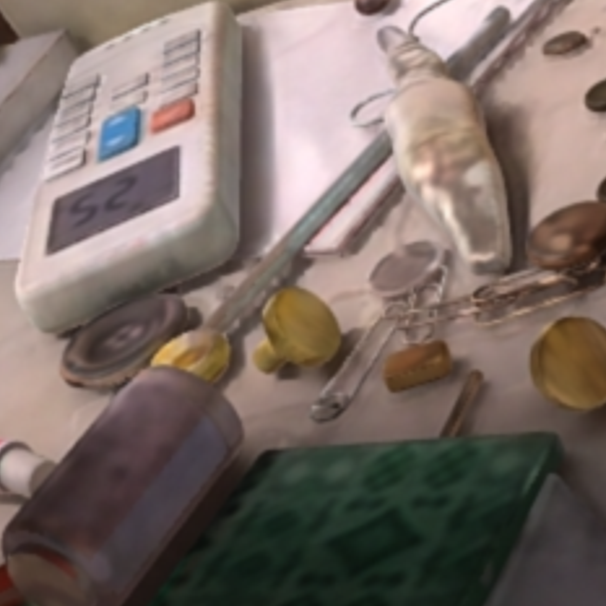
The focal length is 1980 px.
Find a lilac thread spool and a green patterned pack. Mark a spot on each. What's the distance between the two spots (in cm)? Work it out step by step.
Lilac thread spool: at (146, 464), depth ~ 37.9 cm
Green patterned pack: at (388, 526), depth ~ 35.1 cm
Difference in the image plane ~ 4.7 cm
Depth difference = 37.9 - 35.1 = 2.8 cm
Total distance = sqrt(difference in the image plane**2 + depth difference**2) = sqrt(4.7**2 + 2.8**2) = 5.5 cm
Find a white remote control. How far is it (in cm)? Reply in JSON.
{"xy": [128, 204], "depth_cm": 49.1}
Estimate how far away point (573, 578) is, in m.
0.325
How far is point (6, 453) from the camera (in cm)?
42.8
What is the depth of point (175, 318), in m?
0.459
